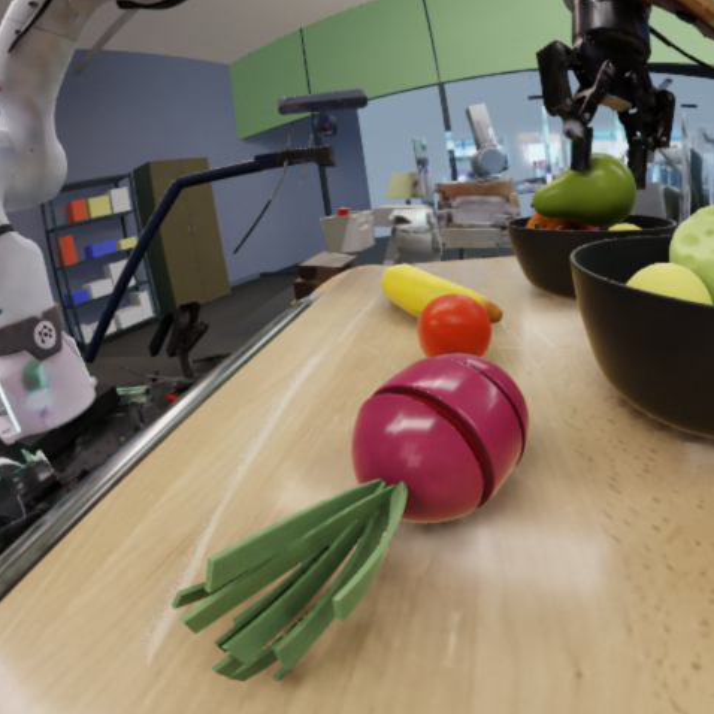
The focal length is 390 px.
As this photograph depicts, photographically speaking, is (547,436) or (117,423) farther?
(117,423)

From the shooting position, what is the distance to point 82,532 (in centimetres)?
12.5

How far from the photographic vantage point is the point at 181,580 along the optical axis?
108mm

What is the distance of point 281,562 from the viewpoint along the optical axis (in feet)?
0.23

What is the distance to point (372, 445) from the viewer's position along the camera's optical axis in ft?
0.36

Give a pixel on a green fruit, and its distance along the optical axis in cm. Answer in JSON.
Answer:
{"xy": [589, 197], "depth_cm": 25.0}

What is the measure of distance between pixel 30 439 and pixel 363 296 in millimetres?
446

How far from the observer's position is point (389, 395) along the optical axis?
0.376 feet

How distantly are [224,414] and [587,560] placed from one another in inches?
7.46

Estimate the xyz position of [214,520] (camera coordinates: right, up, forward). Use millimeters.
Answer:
(-54, -64, 136)

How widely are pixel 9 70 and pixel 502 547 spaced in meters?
0.55

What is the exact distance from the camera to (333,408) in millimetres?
207

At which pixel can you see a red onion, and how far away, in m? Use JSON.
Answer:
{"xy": [396, 472], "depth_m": 0.104}

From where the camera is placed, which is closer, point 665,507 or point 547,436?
point 665,507

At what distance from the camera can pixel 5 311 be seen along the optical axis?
0.33 m

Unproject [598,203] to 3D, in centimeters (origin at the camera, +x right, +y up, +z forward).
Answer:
(19.0, 11.4, 24.8)

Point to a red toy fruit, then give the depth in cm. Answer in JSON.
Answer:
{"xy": [468, 327], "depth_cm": 20.0}

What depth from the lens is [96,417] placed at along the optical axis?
0.46 m

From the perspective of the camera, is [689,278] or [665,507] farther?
[689,278]

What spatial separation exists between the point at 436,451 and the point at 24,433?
0.52 m
